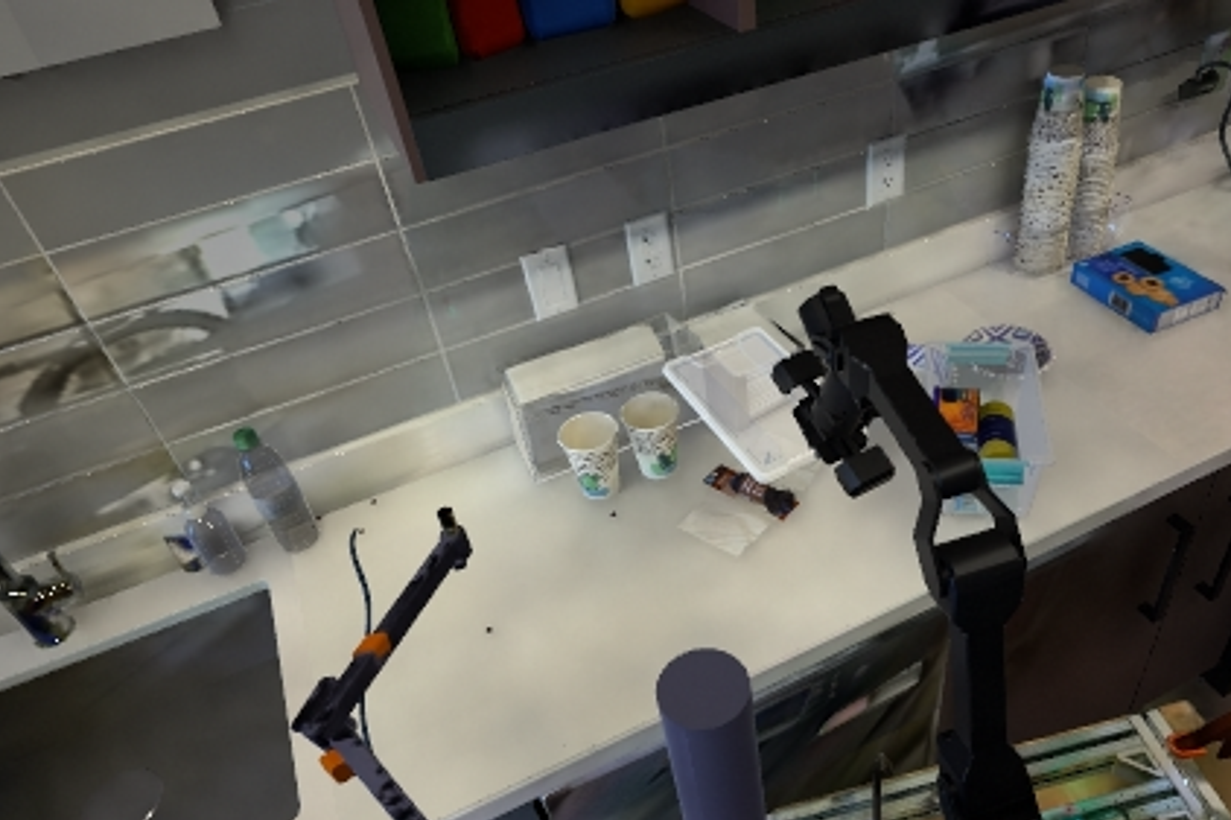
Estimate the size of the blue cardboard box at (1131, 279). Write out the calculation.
Actual span: about 20.7 cm
Opposite edges: (1089, 256), (1195, 315)
Span in the image = sqrt((1195 - 1089)^2 + (315 - 256)^2) = 121 px
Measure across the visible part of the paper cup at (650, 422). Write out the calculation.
Actual span: about 13.3 cm
Opposite edges: (650, 391), (650, 477)
Span in the image = 477 - 391 = 86 px
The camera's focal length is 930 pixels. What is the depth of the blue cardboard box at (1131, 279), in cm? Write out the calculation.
Distance from the camera = focal length * actual span / span in the image = 930 * 20.7 / 121 = 159.1 cm
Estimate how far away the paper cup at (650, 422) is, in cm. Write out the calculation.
Distance from the camera = focal length * actual span / span in the image = 930 * 13.3 / 86 = 143.8 cm
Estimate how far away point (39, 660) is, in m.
1.29
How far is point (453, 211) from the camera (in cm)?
129.0
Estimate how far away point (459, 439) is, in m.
1.49
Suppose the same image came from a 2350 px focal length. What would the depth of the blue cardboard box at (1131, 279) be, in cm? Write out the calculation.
Distance from the camera = focal length * actual span / span in the image = 2350 * 20.7 / 121 = 402.0 cm
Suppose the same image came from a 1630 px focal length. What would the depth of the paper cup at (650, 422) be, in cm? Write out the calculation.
Distance from the camera = focal length * actual span / span in the image = 1630 * 13.3 / 86 = 252.1 cm
